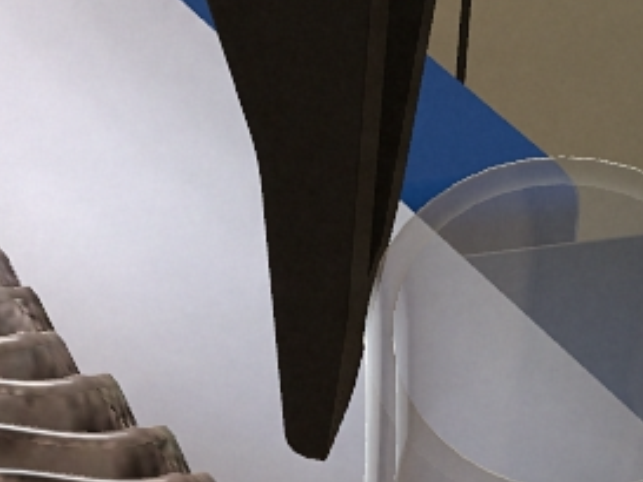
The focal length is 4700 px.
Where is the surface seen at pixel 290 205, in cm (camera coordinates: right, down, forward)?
(-0.2, -0.3, 36.1)

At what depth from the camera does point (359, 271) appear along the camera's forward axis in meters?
0.37

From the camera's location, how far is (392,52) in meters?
0.38

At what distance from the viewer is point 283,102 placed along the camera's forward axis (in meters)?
0.35

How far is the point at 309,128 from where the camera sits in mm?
354

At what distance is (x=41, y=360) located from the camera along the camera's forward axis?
0.54 m

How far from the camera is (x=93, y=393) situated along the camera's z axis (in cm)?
52.7

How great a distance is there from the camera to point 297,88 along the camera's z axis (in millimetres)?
352

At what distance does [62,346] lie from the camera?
541 mm

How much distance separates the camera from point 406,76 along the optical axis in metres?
0.38
